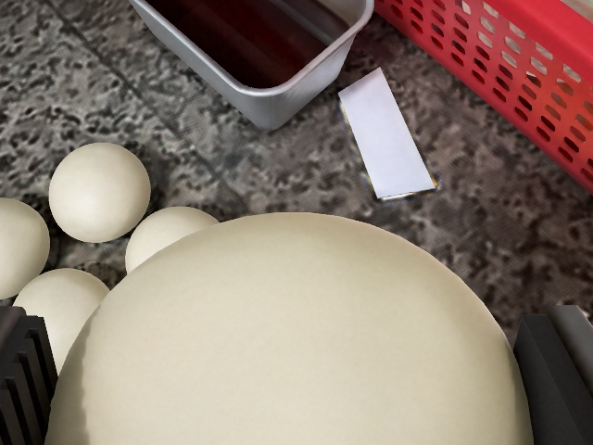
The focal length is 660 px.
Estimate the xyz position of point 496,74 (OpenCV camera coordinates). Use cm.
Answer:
(10.1, -7.5, 33.6)

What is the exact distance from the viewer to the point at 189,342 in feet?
0.249

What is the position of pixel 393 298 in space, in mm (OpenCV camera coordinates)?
(12, 9, 79)

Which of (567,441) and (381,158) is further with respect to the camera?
(381,158)

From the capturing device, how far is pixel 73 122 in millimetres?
380

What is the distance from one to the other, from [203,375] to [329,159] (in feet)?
0.965

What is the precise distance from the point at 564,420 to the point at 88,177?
28.8 centimetres

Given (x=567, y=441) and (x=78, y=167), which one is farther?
(x=78, y=167)

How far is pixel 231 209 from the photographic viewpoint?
13.91 inches

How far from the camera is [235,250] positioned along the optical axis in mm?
85

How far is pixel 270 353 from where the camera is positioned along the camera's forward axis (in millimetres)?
73

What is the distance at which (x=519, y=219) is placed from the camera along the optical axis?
342 mm

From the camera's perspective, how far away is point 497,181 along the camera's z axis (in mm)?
351

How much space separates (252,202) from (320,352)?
0.283 meters

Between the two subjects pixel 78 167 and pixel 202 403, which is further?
pixel 78 167

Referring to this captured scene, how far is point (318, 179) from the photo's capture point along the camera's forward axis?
0.357 metres

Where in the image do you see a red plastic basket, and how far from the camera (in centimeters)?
[555,123], 32.2 centimeters

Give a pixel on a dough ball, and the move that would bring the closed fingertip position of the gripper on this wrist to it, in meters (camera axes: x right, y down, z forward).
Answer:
[8,249], offset (-0.138, -0.003, 0.221)

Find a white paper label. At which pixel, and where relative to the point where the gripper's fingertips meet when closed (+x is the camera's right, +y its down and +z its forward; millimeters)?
(372,124), offset (44, -71, 271)

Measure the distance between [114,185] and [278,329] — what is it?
0.876 ft
